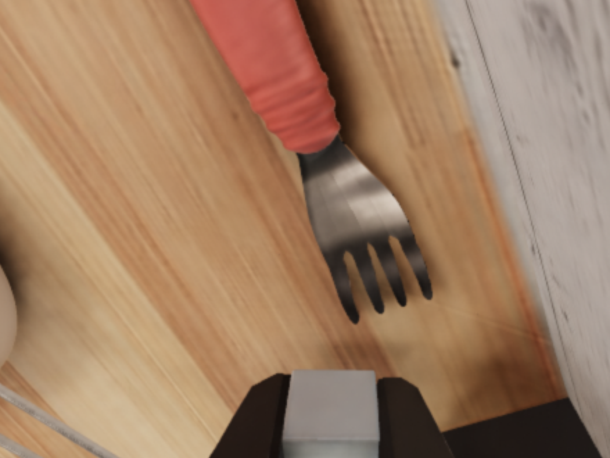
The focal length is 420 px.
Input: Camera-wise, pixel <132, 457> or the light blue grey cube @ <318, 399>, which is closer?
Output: light blue grey cube @ <318, 399>
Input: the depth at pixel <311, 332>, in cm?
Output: 13.8
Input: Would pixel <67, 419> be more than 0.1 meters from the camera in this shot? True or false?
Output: true
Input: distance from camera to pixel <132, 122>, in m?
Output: 0.116
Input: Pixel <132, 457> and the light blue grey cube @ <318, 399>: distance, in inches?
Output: 4.0
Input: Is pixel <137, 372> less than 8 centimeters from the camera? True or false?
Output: false
